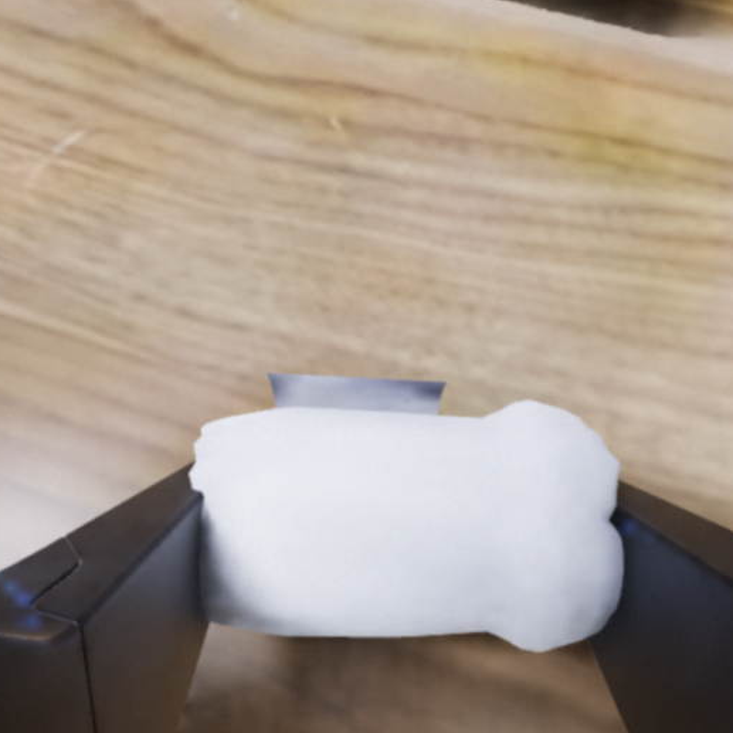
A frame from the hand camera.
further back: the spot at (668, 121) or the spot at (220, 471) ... spot at (668, 121)
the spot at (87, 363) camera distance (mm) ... 134
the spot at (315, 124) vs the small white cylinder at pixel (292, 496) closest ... small white cylinder at pixel (292, 496)
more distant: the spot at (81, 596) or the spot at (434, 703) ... spot at (434, 703)
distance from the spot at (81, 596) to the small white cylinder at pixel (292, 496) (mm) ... 31
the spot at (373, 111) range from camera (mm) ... 158
